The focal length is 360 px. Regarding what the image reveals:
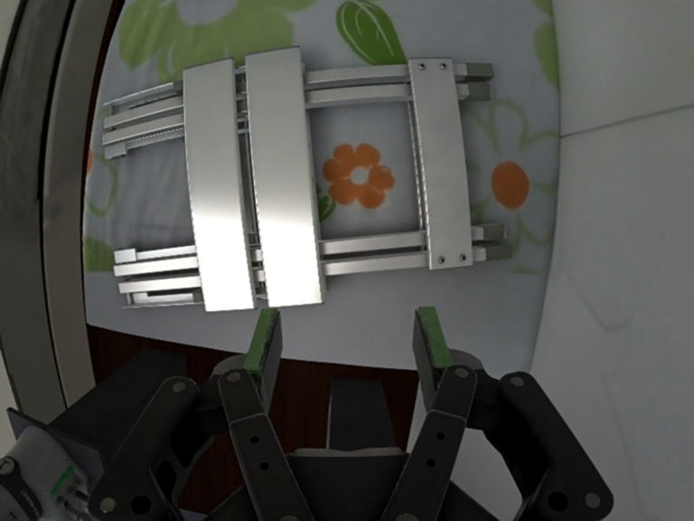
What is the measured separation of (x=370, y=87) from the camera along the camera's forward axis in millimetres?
327

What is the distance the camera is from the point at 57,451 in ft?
1.345

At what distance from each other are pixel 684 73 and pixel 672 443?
0.917 ft

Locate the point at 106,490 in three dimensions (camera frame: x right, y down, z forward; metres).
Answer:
(-0.065, 0.062, 0.068)

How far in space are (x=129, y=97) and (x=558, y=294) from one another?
0.533m

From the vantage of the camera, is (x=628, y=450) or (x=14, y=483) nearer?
(x=628, y=450)

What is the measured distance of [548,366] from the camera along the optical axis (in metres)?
0.365

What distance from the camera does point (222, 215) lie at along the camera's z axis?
1.084ft

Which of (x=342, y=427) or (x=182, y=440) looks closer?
(x=182, y=440)

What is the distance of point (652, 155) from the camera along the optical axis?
0.216 meters

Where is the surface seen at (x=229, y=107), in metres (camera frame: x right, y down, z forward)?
(-0.113, -0.148, 0.315)

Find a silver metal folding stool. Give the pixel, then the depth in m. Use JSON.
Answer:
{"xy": [289, 211], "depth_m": 0.330}

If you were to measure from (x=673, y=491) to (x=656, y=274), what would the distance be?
17.2 centimetres

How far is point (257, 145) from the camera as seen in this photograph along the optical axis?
320mm

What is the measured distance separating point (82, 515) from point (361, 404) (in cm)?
65.3

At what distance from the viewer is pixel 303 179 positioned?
0.325m

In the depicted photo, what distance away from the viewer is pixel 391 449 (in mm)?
91

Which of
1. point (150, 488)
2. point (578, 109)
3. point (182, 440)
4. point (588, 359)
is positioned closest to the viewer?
point (150, 488)
